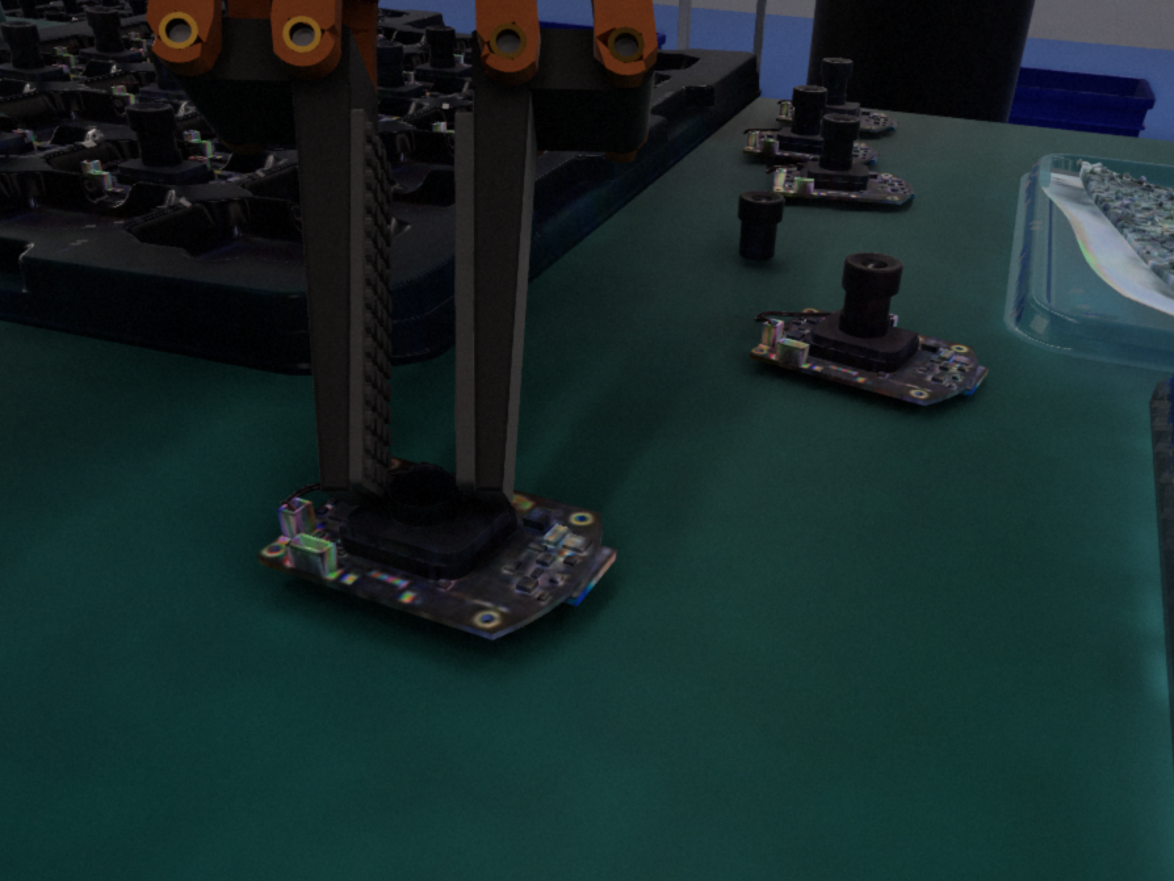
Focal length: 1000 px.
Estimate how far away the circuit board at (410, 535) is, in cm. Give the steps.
Physical size: about 5.7 cm
Edge pixels: (285, 499), (590, 589)
Size in pixels = sqrt((590 - 285)^2 + (589 - 499)^2) = 318 px
Distance = focal length * physical size / size in pixels = 1000 * 5.7 / 318 = 17.9 cm
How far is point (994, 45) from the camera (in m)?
0.693
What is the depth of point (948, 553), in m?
0.197
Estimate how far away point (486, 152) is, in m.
0.165
